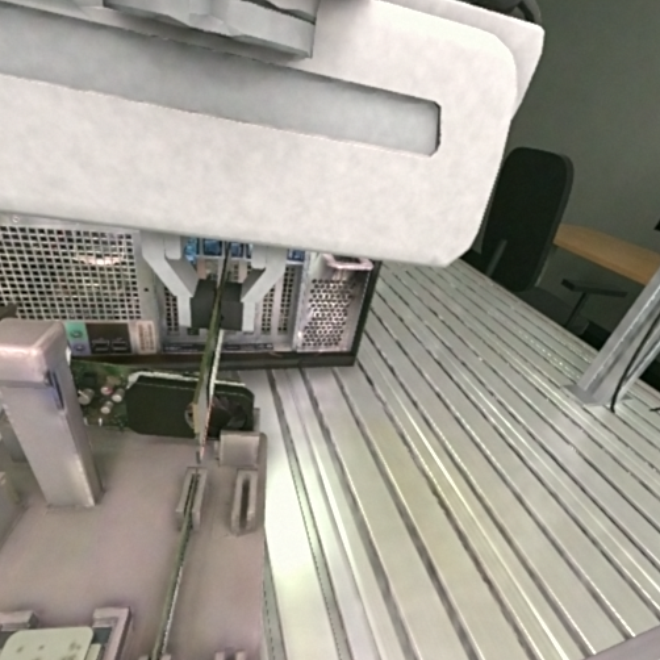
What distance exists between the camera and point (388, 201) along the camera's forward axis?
5.21 inches

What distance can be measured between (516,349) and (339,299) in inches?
13.54

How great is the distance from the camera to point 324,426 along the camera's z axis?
1.251ft

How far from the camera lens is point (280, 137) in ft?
0.38

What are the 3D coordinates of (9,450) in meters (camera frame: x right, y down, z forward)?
(-0.234, 0.089, 0.262)

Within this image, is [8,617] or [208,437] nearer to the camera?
[8,617]

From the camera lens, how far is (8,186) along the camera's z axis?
0.373 feet

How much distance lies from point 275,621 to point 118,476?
0.508ft

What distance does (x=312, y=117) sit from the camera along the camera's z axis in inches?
4.61

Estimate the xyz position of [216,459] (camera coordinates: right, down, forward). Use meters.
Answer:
(-0.095, 0.110, 0.301)

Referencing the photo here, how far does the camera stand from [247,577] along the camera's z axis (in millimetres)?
228

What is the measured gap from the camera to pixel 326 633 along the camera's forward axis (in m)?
0.21

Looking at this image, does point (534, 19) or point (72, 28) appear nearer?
point (72, 28)

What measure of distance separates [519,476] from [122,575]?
0.34 metres

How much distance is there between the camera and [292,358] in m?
0.42

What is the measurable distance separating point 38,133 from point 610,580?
0.43m

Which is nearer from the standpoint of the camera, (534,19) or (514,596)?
(534,19)
